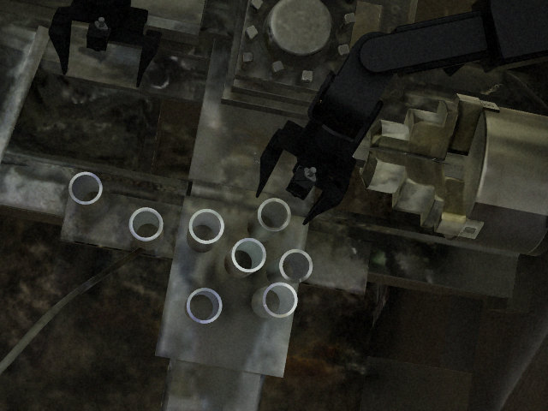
(1) Looking at this photo, what's the depth of the tube at pixel [267, 206]? Tell me briefly.
Solution: The tube at pixel [267, 206] sits about 4.3 feet away.
(2) Find the depth of pixel [365, 51]. Tell me briefly.
Solution: Close to 3.6 feet.
(3) distance from camera to pixel [185, 104]? Tell me briefly.
Solution: Looks like 5.3 feet.
